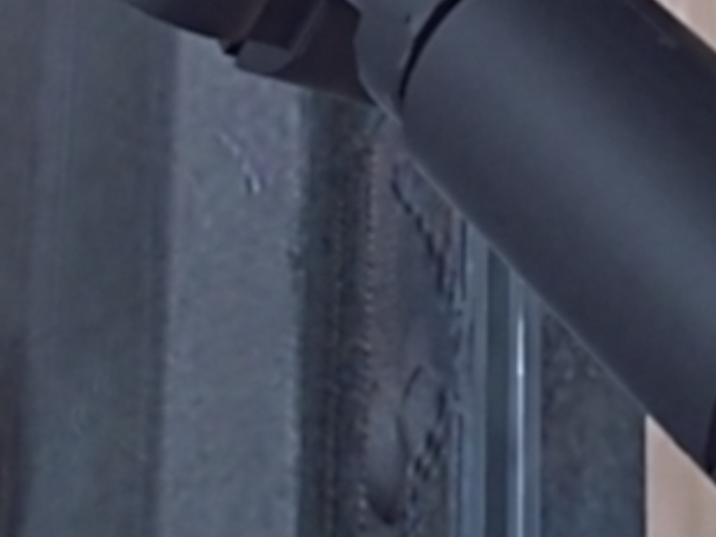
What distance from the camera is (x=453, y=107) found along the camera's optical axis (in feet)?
1.373

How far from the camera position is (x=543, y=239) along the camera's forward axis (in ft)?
1.312

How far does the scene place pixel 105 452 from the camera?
225.9cm

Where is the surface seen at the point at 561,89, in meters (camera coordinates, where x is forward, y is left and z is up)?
(0.402, -0.038, 0.034)

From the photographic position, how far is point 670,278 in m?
0.374

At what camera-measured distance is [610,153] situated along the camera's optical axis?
390 mm

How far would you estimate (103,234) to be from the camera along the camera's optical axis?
232.0 centimetres

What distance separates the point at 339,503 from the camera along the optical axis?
1995 millimetres

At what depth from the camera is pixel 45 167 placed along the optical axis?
2.415 meters

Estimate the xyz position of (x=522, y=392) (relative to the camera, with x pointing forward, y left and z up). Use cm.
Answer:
(182.9, -14.1, -10.6)

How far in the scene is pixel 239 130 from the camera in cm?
218.6

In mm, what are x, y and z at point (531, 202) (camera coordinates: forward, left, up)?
(401, -33, 12)
